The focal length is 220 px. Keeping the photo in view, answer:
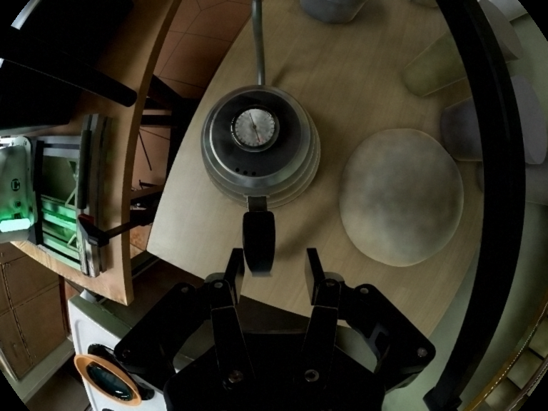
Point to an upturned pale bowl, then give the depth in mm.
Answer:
(387, 194), 207 mm

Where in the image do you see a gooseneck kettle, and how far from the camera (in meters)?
(253, 220), 0.166 meters

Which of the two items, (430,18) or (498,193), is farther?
(430,18)

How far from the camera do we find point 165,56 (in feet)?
3.47

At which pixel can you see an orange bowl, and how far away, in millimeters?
[82,359], 273 millimeters

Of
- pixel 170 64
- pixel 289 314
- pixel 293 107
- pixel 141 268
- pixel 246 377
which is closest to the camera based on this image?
pixel 246 377

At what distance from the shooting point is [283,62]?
249mm

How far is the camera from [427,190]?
0.20 metres

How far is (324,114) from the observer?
25.8cm

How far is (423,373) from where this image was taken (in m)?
0.26

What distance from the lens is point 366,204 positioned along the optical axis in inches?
8.78

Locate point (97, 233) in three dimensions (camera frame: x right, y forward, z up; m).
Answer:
(-0.242, 0.232, -0.039)

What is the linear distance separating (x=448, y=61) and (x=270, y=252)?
0.28 meters

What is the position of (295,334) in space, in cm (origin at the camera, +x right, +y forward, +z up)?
(0.9, 8.3, -5.5)

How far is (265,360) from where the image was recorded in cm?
7.0

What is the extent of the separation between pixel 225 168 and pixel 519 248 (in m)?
0.20

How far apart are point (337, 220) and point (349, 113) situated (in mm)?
140

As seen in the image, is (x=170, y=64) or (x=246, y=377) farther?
(x=170, y=64)

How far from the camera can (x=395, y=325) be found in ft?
0.26

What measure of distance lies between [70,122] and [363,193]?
520 mm
